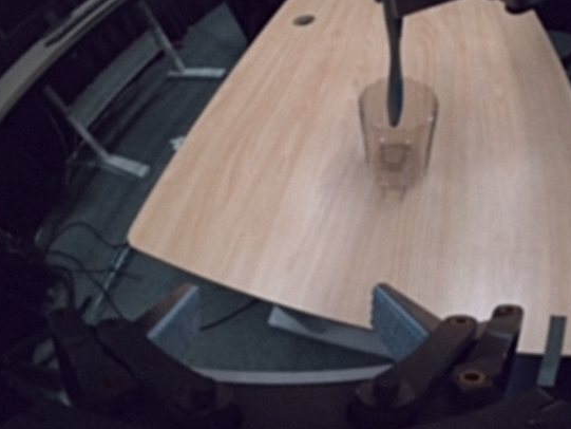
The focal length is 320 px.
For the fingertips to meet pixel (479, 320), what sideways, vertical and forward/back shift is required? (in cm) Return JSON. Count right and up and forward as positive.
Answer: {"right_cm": 17.8, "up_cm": -6.3, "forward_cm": 7.3}
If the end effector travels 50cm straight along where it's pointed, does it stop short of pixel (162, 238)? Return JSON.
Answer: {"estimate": false}
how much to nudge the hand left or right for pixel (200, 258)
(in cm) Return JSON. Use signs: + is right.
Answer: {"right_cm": -9.4}
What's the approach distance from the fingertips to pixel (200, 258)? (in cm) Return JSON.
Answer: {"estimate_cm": 19.2}
